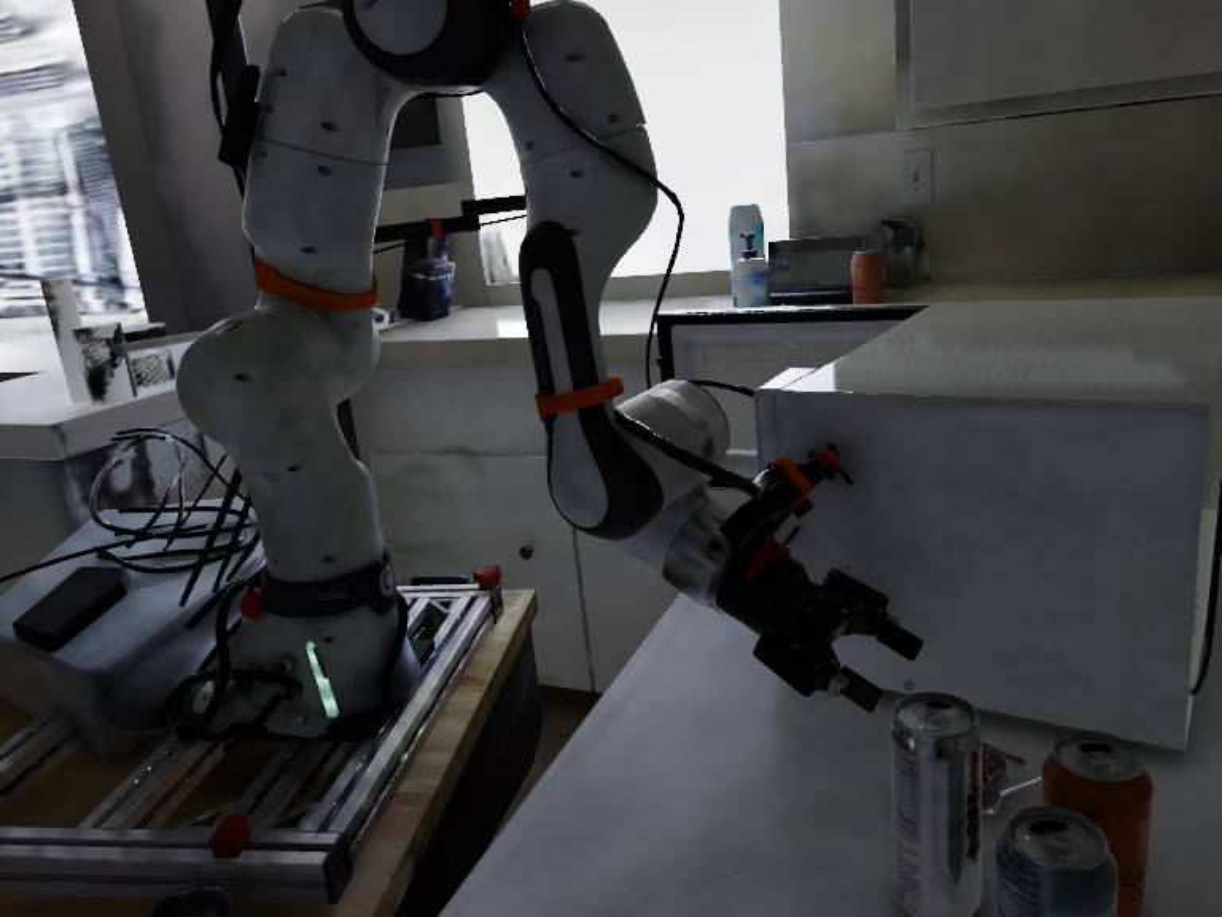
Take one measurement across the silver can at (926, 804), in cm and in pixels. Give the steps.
Real size: about 5.7 cm
Edges: (893, 804), (981, 804)
Size in the image = 981 - 893 = 88 px
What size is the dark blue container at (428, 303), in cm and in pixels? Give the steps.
Real size: about 16.2 cm
Edges: (421, 321), (428, 259)
Size in the image = sqrt((428 - 421)^2 + (321 - 259)^2) = 62 px
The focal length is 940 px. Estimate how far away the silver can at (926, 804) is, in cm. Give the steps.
Distance from the camera = focal length * real size / size in the image = 940 * 5.7 / 88 = 60.9 cm
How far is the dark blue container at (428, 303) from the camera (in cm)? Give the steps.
Distance from the camera = focal length * real size / size in the image = 940 * 16.2 / 62 = 245.6 cm
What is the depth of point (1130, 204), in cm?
200.3
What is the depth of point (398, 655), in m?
0.920
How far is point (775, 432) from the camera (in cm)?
91.2
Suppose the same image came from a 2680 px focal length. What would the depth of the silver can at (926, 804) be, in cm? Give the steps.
Distance from the camera = focal length * real size / size in the image = 2680 * 5.7 / 88 = 173.6 cm
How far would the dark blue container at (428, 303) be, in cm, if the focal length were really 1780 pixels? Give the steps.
Distance from the camera = focal length * real size / size in the image = 1780 * 16.2 / 62 = 465.1 cm
